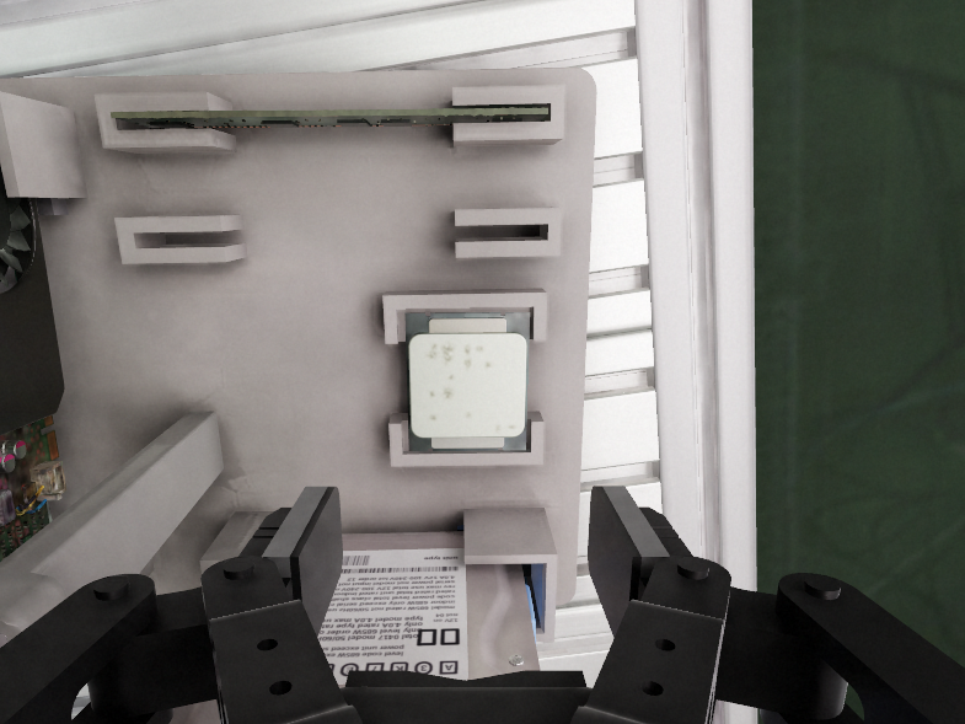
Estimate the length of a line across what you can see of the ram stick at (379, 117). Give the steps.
Actual size: about 13.3 cm
Edges: (120, 120), (545, 116)
Apparent size = sqrt((545 - 120)^2 + (120 - 116)^2) = 425 px
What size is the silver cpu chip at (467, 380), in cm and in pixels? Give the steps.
Actual size: about 5.2 cm
Edges: (467, 312), (467, 451)
Apparent size = 451 - 312 = 139 px
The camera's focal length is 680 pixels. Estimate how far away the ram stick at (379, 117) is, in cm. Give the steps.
Distance = focal length * actual size / apparent size = 680 * 13.3 / 425 = 21.3 cm
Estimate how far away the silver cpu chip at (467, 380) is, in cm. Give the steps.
Distance = focal length * actual size / apparent size = 680 * 5.2 / 139 = 25.4 cm
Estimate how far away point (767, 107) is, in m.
0.997
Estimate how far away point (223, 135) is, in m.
0.225
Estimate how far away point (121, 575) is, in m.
0.111
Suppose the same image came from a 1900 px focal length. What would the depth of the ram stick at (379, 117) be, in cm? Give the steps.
Distance = focal length * actual size / apparent size = 1900 * 13.3 / 425 = 59.5 cm
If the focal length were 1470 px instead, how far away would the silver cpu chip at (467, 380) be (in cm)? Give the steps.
Distance = focal length * actual size / apparent size = 1470 * 5.2 / 139 = 55.0 cm
